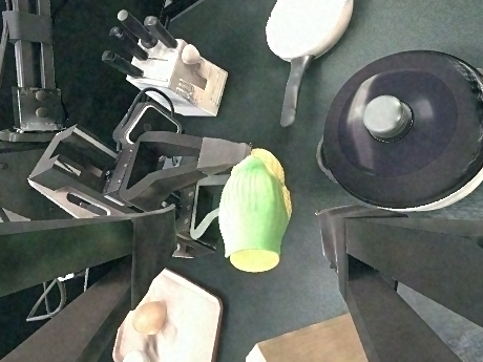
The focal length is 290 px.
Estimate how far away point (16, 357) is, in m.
0.057
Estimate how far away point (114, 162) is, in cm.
19.9
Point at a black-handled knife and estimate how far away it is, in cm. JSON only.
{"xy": [131, 71], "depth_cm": 36.3}
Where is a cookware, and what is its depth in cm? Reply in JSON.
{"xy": [412, 102], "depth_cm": 19.8}
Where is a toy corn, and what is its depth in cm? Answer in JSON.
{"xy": [254, 181], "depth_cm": 14.9}
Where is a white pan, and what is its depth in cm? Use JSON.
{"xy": [306, 23], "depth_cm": 38.9}
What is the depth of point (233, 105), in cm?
44.5
